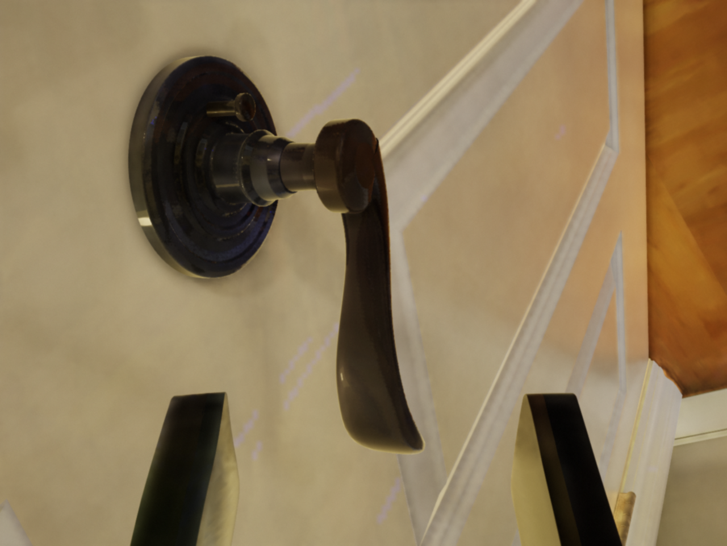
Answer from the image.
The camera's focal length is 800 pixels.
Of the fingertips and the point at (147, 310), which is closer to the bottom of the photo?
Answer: the fingertips
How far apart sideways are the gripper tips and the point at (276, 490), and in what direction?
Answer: 33 millimetres to the left
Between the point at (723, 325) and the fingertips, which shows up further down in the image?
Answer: the fingertips
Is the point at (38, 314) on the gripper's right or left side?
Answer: left
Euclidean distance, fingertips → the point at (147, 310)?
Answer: ~119 millimetres
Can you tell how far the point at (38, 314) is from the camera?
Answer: ~188 millimetres
